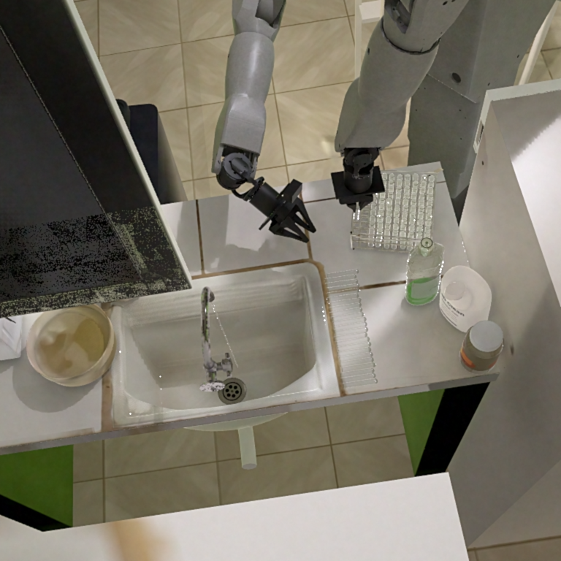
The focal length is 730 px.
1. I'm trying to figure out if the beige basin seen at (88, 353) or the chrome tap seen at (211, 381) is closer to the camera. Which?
The chrome tap.
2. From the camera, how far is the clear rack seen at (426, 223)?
1.60 m.
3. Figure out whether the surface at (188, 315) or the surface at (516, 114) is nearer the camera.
The surface at (516, 114).
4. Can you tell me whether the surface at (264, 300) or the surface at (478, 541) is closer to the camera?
The surface at (264, 300).
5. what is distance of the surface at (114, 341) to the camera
1.58 m.
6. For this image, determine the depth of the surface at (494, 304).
1.47 m.
